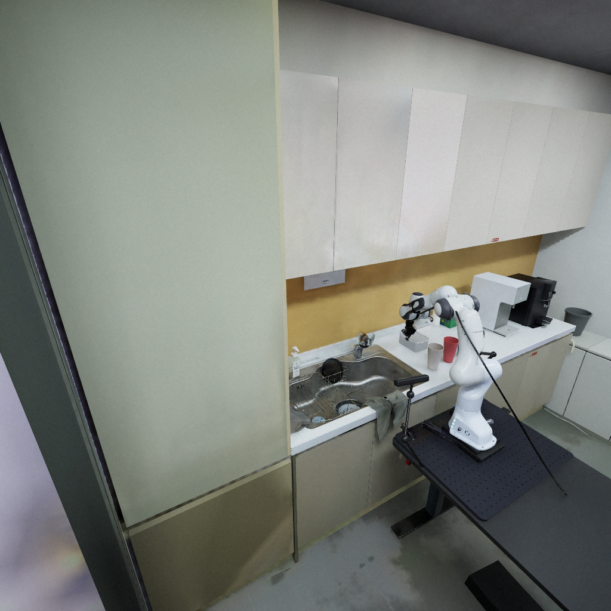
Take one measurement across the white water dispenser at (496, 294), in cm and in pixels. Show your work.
Actual span ≈ 42.0 cm
Endpoints: (488, 329), (502, 275)
Span in pixels = √((502 - 488)² + (329 - 275)²) = 56 px
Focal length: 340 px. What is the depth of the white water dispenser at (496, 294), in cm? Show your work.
Depth = focal length · actual span / span in pixels = 340 · 42.0 / 56 = 255.0 cm
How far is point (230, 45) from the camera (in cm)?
89.4
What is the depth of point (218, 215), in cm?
102.5
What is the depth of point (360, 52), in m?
1.40
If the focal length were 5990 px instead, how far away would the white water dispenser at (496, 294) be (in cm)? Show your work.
Depth = focal length · actual span / span in pixels = 5990 · 42.0 / 56 = 4492.5 cm
